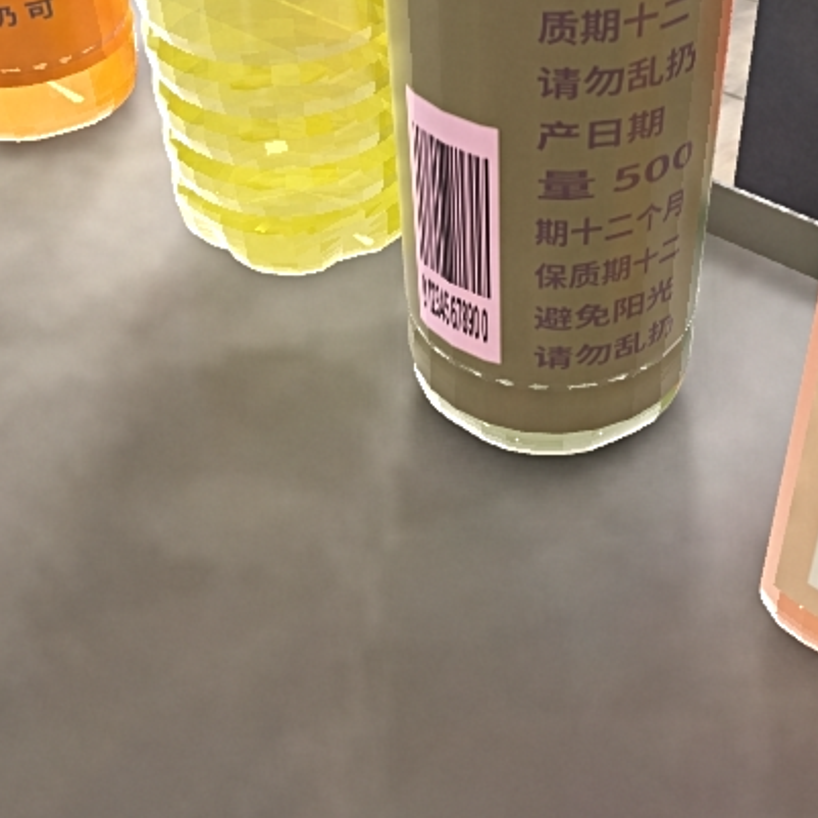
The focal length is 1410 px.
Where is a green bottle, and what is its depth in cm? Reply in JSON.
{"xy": [596, 151], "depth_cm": 25.2}
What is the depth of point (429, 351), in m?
0.305
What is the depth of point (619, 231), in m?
0.267
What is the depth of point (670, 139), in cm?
25.8
